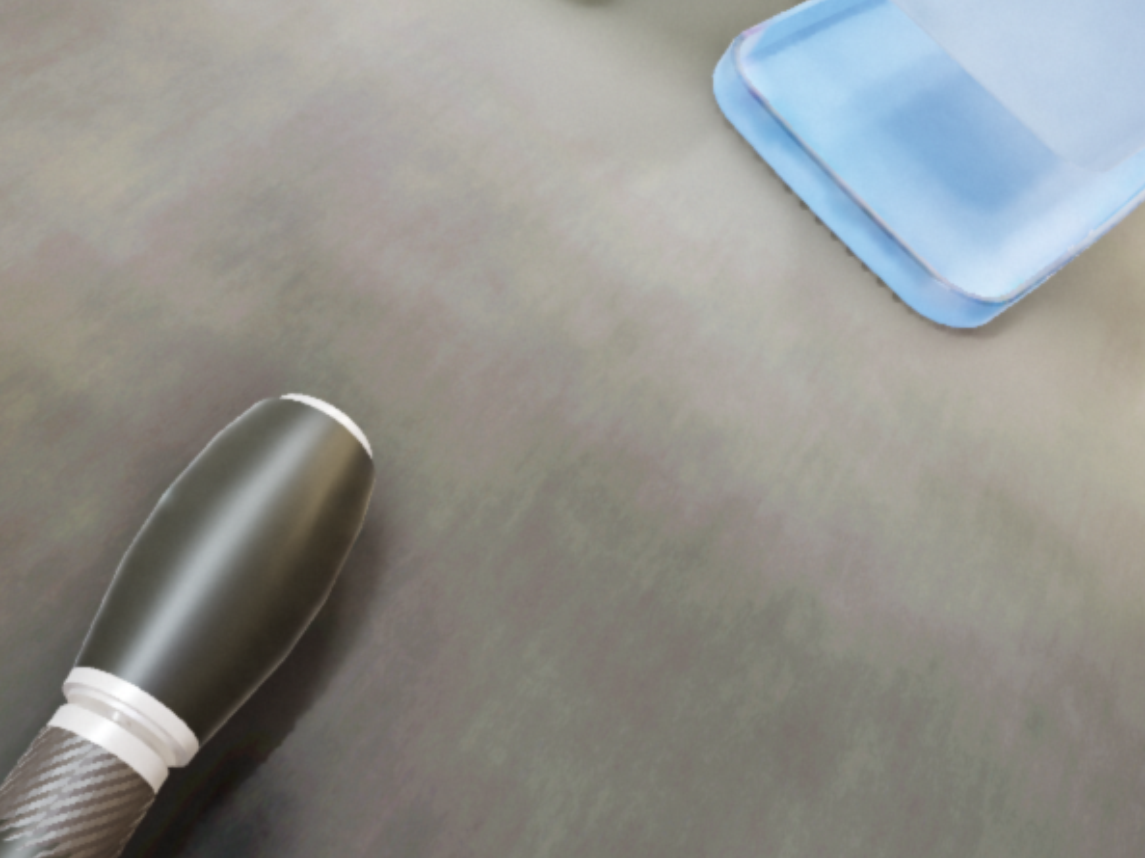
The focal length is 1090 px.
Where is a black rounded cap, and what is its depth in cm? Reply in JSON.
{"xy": [214, 560], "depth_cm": 11.9}
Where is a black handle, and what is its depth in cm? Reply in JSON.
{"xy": [70, 801], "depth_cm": 10.8}
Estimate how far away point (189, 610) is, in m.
0.117
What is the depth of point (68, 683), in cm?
11.6
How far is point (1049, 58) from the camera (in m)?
0.183
